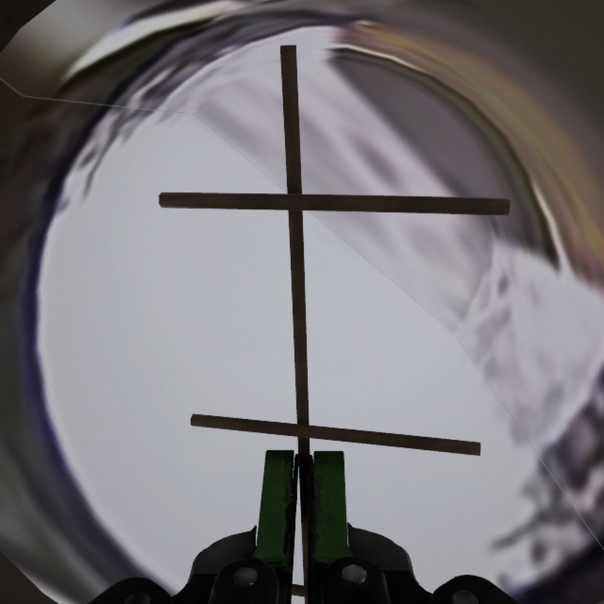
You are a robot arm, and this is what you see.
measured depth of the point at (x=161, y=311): 43.6cm
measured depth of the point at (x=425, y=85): 36.6cm
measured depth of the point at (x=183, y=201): 12.1cm
